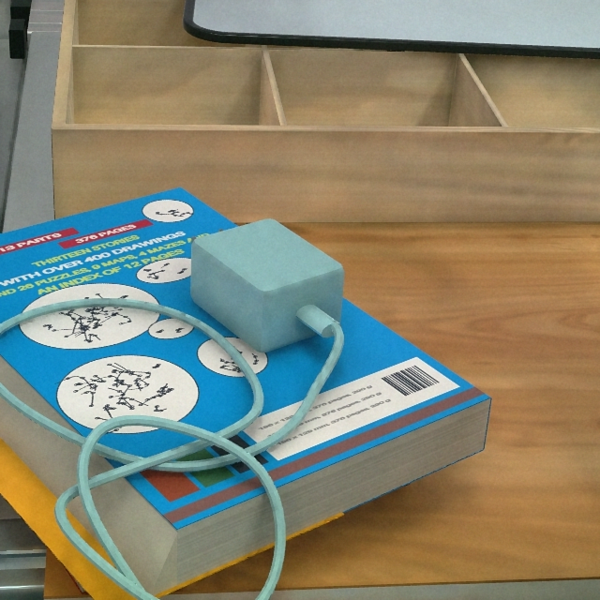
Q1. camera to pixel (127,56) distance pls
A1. 29.5 inches

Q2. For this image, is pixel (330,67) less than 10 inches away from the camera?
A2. No

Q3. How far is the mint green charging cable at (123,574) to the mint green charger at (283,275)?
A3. 5.2 inches

